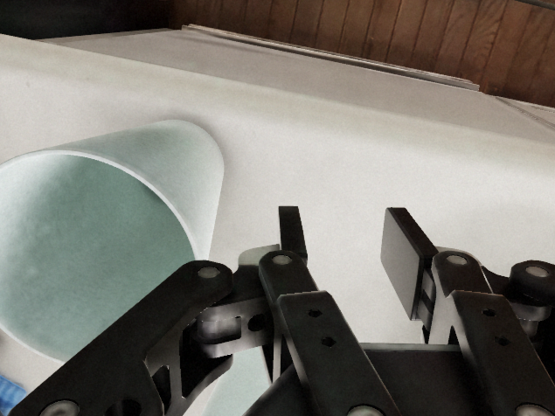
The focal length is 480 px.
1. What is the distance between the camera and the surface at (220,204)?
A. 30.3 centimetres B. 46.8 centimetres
A.
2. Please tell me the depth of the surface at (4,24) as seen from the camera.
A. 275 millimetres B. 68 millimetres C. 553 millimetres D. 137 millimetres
C.
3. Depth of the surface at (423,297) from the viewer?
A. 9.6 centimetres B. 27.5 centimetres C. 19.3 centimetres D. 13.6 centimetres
D.
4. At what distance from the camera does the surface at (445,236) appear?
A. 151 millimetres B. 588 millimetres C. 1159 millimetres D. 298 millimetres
D.
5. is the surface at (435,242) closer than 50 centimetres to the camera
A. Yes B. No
A.
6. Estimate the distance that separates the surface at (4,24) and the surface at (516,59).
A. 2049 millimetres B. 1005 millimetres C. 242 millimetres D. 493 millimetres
B.
